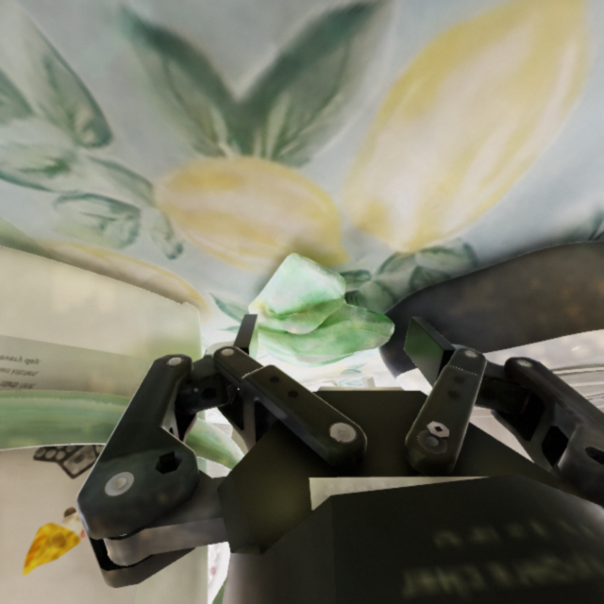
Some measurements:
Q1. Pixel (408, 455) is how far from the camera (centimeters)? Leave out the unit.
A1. 7.1

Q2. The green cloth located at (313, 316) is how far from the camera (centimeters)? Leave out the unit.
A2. 16.9

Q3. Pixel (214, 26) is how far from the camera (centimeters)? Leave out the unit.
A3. 6.9

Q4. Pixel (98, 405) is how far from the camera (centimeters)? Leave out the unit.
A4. 10.6

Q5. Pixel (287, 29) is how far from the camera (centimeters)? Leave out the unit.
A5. 7.0

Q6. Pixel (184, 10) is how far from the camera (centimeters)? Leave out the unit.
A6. 6.7

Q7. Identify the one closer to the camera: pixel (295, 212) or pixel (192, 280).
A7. pixel (295, 212)

